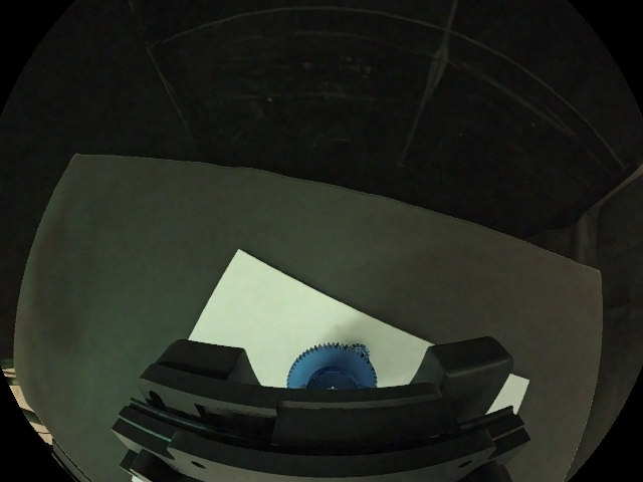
Operator: Estimate the distance from the camera to the surface at (x=328, y=335).
Robot: About 20.8 cm.
Operator: Say which is nearer to the lens: the surface at (x=282, y=332) or the surface at (x=290, y=242).
Robot: The surface at (x=282, y=332).
Operator: What's the camera depth reading for the surface at (x=210, y=299)?
Robot: About 22.0 cm.
Operator: Depth estimate for the surface at (x=539, y=328), please.
Robot: About 20.2 cm.
Operator: What's the depth of the surface at (x=181, y=260) in this frame?
Robot: About 24.2 cm.
Operator: Can you estimate how far the surface at (x=210, y=299) is from the surface at (x=193, y=323)?
Robot: About 3.7 cm.
Operator: In this image, is the surface at (x=193, y=323) over 28 cm away from the camera? Write 1 for yes and 0 for no.
Robot: 0
